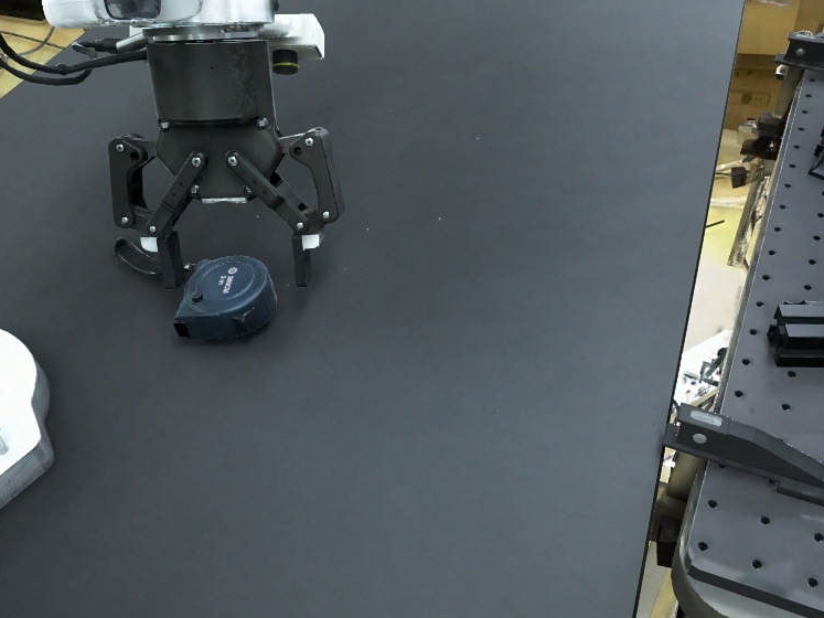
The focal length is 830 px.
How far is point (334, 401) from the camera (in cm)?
54.9
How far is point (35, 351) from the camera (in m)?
0.584
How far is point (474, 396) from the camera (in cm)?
54.9
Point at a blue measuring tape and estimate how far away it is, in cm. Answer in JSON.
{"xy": [248, 304], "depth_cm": 56.6}
